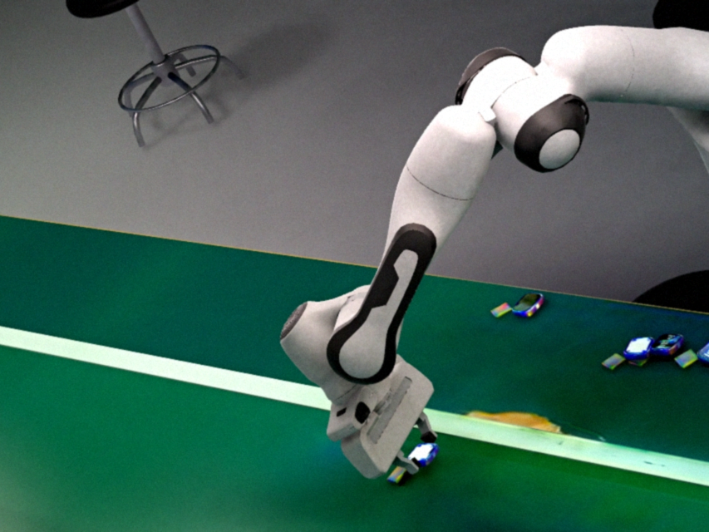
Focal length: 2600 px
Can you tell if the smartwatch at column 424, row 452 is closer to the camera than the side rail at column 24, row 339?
yes
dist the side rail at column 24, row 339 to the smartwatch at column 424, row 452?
113 cm
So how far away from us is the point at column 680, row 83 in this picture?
375 cm
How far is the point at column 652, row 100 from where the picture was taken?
376 cm
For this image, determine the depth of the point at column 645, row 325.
399 cm
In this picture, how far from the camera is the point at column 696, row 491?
361 cm
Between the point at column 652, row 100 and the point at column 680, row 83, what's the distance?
5 cm
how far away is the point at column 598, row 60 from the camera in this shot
366 cm
